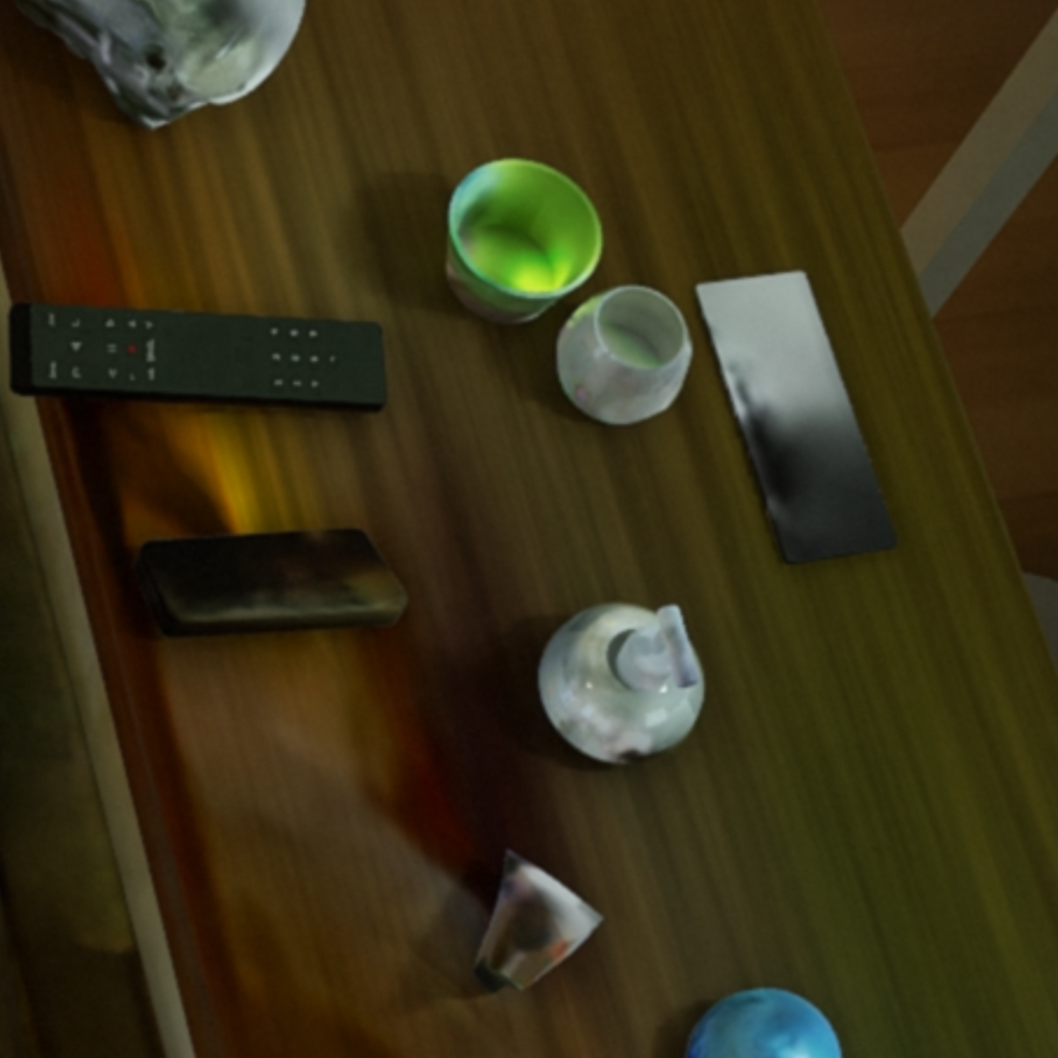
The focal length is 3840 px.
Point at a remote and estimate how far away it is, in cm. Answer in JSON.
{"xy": [329, 376], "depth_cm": 180.0}
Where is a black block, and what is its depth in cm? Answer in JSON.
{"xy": [315, 597], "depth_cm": 174.1}
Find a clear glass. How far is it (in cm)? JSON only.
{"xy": [604, 350], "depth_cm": 180.5}
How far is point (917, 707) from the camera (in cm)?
180.7
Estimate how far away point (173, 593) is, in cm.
172.8
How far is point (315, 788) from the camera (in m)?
1.727
